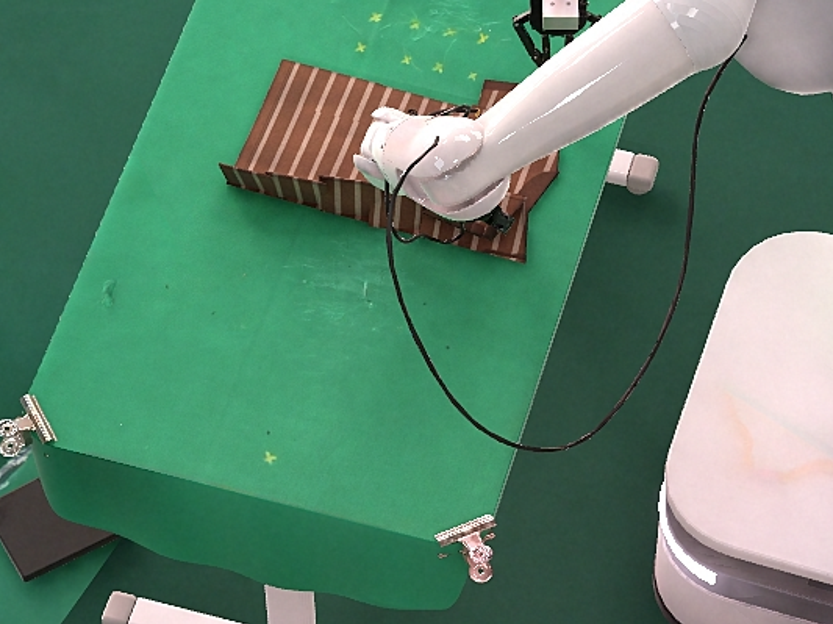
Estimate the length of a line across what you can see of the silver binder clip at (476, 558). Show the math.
Physical size ≈ 7.5 cm
Edges: (462, 524), (485, 581)
Size in the image = √((485 − 462)² + (581 − 524)²) = 61 px
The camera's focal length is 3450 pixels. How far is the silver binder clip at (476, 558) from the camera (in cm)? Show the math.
Distance = focal length × physical size / size in the image = 3450 × 7.5 / 61 = 424.2 cm
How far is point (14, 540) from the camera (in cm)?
487.7
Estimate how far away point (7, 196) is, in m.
5.25
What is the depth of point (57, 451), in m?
4.21
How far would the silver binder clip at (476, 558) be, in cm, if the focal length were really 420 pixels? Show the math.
Distance = focal length × physical size / size in the image = 420 × 7.5 / 61 = 51.6 cm
